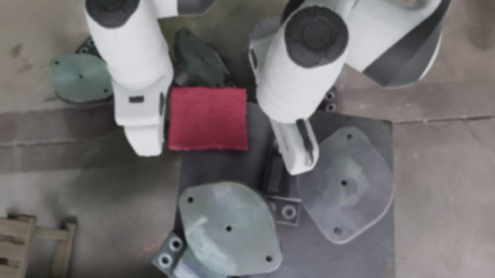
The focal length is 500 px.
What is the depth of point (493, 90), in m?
1.169
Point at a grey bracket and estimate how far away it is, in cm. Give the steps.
Pixel: (230, 212)
Opposite edges: (179, 205), (262, 272)
Size in pixels = √((262 − 179)² + (272 − 205)²) = 107 px
Actual size ≈ 15.5 cm
Distance from the camera = focal length × actual size / size in pixels = 500 × 15.5 / 107 = 72.4 cm
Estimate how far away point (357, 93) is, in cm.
119.4
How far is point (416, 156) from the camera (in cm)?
113.9
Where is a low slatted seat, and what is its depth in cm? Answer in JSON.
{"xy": [11, 260], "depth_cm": 90.4}
